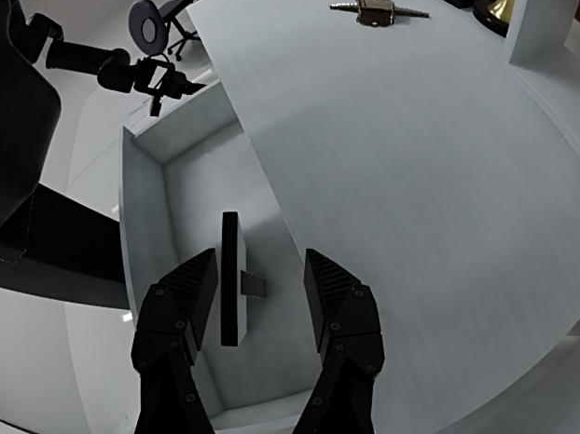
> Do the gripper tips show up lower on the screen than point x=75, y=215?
Yes.
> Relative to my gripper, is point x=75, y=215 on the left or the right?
Left, that's it.
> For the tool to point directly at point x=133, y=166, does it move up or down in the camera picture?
Up in the wrist-cam view.
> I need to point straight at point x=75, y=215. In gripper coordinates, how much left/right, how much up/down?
To line the gripper up with point x=75, y=215 in its own frame, it should move 355 millimeters to the left and 54 millimeters down.
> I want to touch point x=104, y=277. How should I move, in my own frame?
Approximately 300 millimeters to the left, 167 millimeters down and 189 millimeters forward.
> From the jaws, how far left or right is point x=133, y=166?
From here, 247 millimeters to the left.
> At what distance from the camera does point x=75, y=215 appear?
Close to 399 millimeters.
